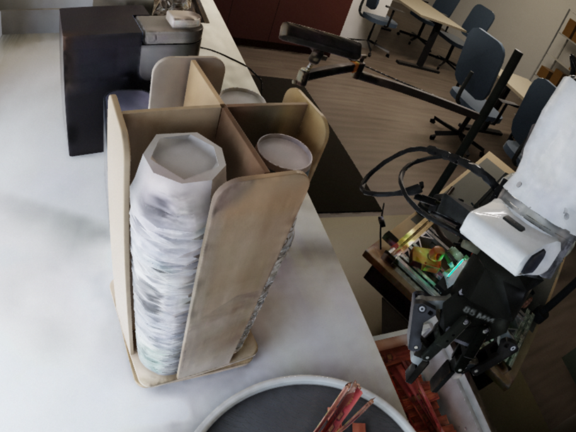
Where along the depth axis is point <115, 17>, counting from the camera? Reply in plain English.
Close to 80.2 centimetres.
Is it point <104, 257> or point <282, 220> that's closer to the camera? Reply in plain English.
It's point <282, 220>.
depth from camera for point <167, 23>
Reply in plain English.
Estimated at 83.9 centimetres.
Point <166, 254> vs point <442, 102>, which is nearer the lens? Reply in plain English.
Point <166, 254>, I think.
